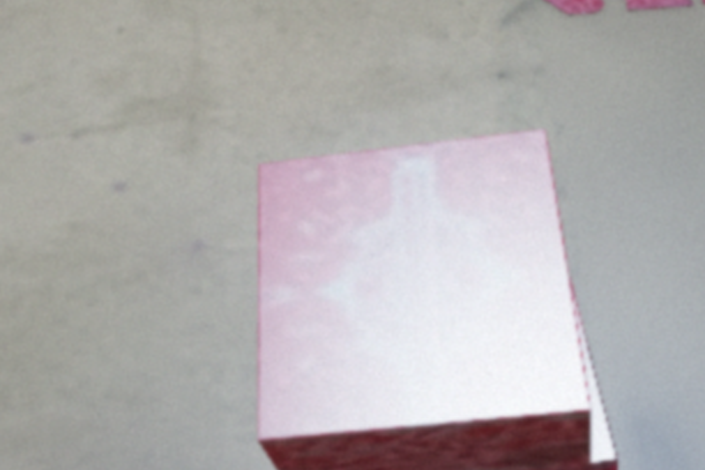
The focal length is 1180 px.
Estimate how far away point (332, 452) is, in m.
0.517
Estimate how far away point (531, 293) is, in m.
0.518
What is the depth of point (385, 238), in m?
0.546
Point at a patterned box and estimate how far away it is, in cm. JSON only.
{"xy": [464, 309], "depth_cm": 51.9}
